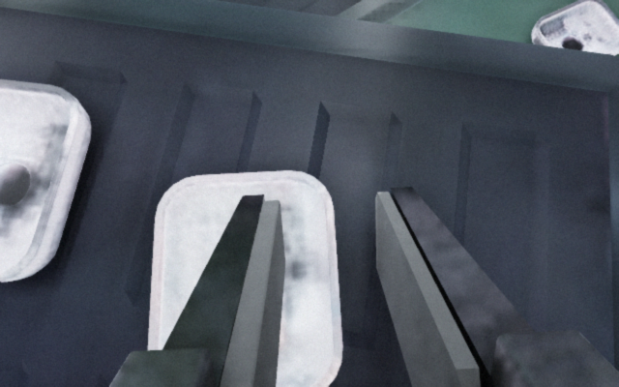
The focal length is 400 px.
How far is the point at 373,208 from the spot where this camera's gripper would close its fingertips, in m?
0.019

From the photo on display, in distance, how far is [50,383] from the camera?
0.266ft

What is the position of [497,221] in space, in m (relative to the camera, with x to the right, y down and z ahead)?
(0.043, 0.006, 0.090)

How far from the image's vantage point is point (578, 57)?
0.096 m

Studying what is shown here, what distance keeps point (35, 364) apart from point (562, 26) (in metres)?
0.273

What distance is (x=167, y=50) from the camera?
4.01 inches

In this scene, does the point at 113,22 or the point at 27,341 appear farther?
the point at 113,22

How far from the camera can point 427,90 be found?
9.7 centimetres

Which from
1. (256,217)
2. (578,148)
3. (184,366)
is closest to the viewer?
(184,366)

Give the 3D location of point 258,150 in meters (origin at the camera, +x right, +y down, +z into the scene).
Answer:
(-0.012, -0.010, 0.094)

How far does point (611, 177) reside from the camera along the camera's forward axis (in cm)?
9.0

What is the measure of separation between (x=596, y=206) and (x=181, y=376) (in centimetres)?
9.5

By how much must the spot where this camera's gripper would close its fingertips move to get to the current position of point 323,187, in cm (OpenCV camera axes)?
(-0.1, -0.8, 0.3)

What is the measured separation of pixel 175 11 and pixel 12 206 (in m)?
0.061

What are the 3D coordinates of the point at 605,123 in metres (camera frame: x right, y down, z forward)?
(0.071, -0.017, 0.094)

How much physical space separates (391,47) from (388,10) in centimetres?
14.4

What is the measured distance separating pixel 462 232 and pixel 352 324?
1.27 inches

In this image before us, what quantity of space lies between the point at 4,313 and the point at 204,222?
0.154ft

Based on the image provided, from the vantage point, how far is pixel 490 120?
0.312ft

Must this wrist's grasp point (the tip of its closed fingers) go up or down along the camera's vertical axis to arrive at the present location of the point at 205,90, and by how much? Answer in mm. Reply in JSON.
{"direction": "up", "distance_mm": 33}

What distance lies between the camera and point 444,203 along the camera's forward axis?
0.090 metres

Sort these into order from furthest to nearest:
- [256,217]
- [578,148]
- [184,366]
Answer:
[578,148] > [256,217] > [184,366]

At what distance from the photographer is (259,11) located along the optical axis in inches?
3.98

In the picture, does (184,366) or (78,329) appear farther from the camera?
(78,329)

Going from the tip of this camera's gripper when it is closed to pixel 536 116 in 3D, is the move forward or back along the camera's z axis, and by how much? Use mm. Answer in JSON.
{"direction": "forward", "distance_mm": 19}

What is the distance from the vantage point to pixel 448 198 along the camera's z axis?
90 mm

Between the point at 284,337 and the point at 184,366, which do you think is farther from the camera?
the point at 284,337
